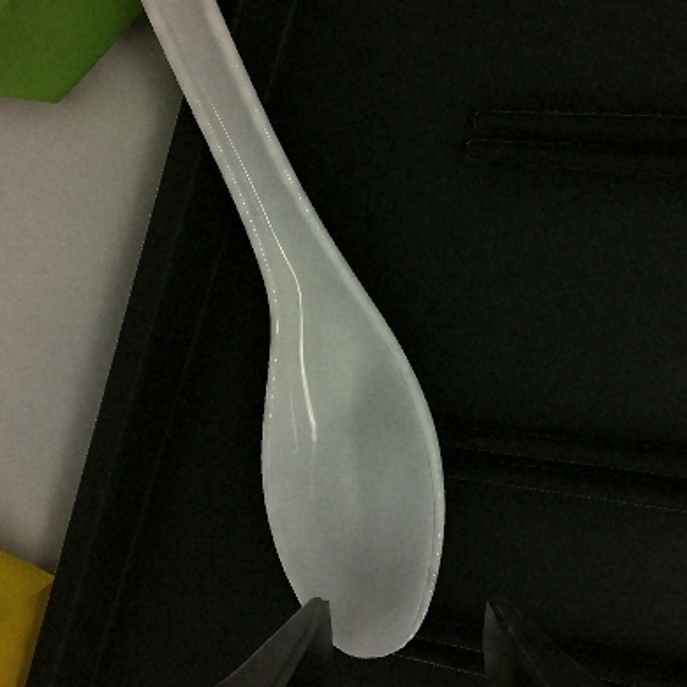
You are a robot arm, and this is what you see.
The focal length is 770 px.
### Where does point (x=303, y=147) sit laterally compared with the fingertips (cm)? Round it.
My estimate is 2 centimetres left.

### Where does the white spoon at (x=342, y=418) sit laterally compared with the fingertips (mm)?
For the white spoon at (x=342, y=418): 14 millimetres left.

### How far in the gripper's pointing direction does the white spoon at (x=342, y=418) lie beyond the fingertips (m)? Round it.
0.05 metres ahead.

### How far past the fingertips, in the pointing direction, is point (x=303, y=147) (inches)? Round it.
3 inches from the fingertips.

